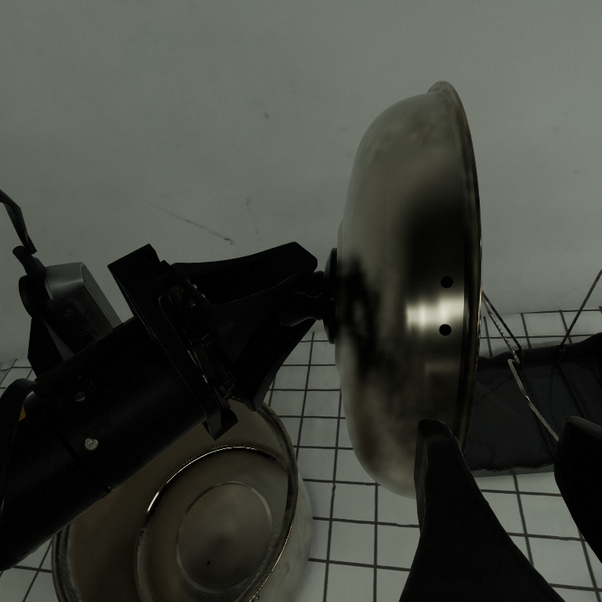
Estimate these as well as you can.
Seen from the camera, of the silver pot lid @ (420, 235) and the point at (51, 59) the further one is the point at (51, 59).
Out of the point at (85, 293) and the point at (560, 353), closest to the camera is the point at (85, 293).
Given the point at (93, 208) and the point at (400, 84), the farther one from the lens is the point at (93, 208).
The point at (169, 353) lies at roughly 7.0 inches from the camera.
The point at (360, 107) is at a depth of 15.2 inches.
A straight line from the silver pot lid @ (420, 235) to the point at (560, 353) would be 18.1 inches long.
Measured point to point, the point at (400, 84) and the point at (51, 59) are 11.9 inches apart.
